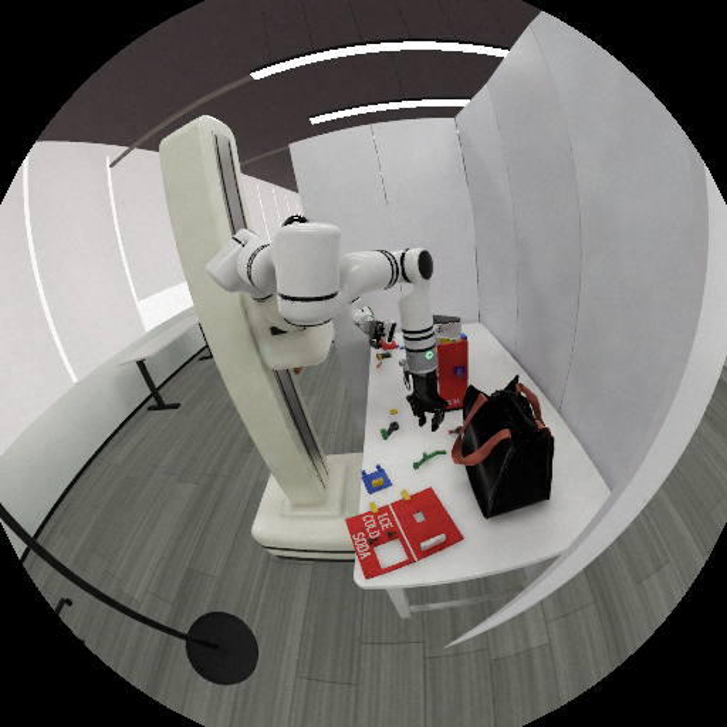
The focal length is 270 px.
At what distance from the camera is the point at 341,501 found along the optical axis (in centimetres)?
100.9

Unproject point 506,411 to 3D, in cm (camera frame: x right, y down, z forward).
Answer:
(28.2, 9.4, 48.4)

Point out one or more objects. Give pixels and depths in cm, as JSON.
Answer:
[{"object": "black bag", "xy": [507, 482], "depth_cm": 43.4}, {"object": "door", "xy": [443, 530], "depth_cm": 45.8}]

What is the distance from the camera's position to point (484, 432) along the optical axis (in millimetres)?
495

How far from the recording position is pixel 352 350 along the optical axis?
1516 mm

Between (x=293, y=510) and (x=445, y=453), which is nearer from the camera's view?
(x=445, y=453)

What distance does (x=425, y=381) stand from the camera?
504 millimetres

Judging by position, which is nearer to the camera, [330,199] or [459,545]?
[459,545]

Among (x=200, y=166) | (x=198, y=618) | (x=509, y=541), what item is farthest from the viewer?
(x=198, y=618)

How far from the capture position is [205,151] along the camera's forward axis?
1.449ft

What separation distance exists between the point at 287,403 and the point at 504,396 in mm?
627

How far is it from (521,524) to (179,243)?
102.9cm

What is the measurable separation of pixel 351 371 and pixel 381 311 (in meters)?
0.403

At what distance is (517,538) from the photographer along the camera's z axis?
0.398 m

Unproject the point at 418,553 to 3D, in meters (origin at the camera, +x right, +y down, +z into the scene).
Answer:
(0.104, 0.361, 0.427)

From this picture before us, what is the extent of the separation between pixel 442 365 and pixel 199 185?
79.1 cm

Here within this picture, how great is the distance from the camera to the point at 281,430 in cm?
81.2

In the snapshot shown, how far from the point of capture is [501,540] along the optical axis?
407 mm
